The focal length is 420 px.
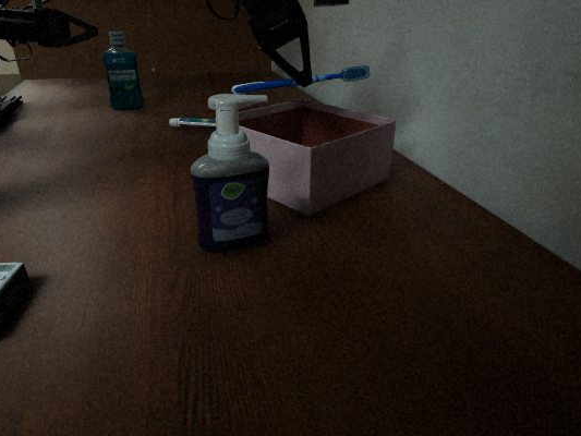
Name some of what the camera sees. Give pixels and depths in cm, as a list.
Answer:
- pink open box (299,132): 76.2 cm
- teal mouthwash bottle (121,72): 97.9 cm
- teal toothpaste tube (188,122): 88.1 cm
- pump bottle (229,213): 44.6 cm

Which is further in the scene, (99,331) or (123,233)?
(123,233)

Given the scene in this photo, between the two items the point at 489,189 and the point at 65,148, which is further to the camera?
the point at 65,148

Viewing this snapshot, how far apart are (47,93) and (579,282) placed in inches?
50.97

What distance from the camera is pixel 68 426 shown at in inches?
11.09

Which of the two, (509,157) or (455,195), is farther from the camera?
(455,195)

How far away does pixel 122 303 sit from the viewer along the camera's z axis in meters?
0.393

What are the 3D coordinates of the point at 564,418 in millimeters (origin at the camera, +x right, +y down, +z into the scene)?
(189, 138, 292)

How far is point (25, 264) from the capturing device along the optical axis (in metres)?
0.447

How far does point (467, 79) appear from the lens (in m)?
0.582

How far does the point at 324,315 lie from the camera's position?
38.2cm

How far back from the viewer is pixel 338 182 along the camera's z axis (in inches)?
22.45

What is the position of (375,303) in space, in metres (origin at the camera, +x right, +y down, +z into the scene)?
(0.080, 0.080, 0.398)

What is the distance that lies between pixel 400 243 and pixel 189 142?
1.602 ft

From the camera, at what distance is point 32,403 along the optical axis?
297 millimetres

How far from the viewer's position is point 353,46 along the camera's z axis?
0.901 meters

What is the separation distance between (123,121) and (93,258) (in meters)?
0.566

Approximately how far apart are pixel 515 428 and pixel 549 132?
12.88 inches
